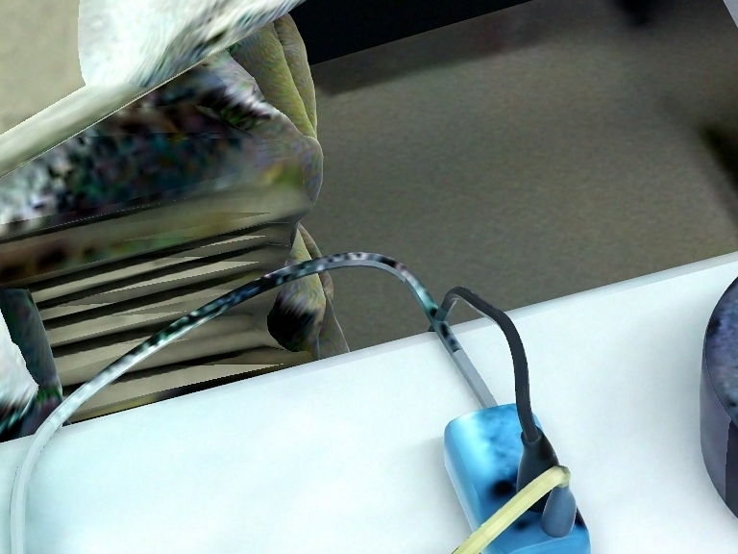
**Question:** Does the spot at pixel (27, 133) sit beyond the 49 centimetres mark from the camera?
A) Yes
B) No
**Answer:** A

**Question:** How far from the camera would you say the spot at pixel (52, 257) is?
A) 107.0 centimetres
B) 70.3 centimetres
C) 46.2 centimetres
D) 162.8 centimetres
**Answer:** A

**Question:** i need the depth for the grey cable located at (487, 396)
A) 211.4 centimetres
B) 50.4 centimetres
C) 103.2 centimetres
**Answer:** C

**Question:** Distance of the heaped bags located at (171, 117) relative to the grey cable located at (487, 396)?
A) 25.8 centimetres
B) 14.7 centimetres
**Answer:** B

